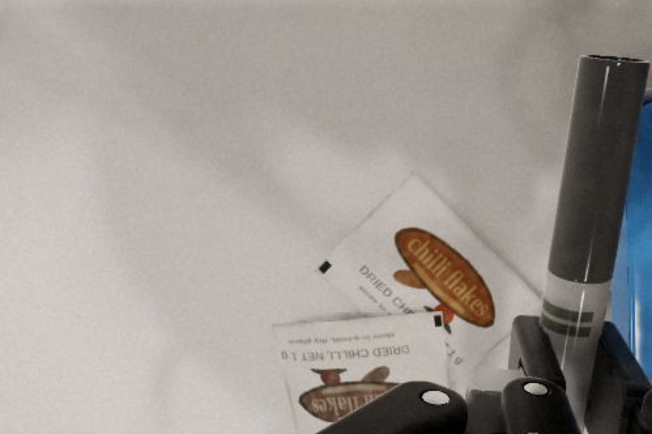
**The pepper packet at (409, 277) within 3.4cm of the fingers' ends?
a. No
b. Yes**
a

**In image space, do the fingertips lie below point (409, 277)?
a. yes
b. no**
a

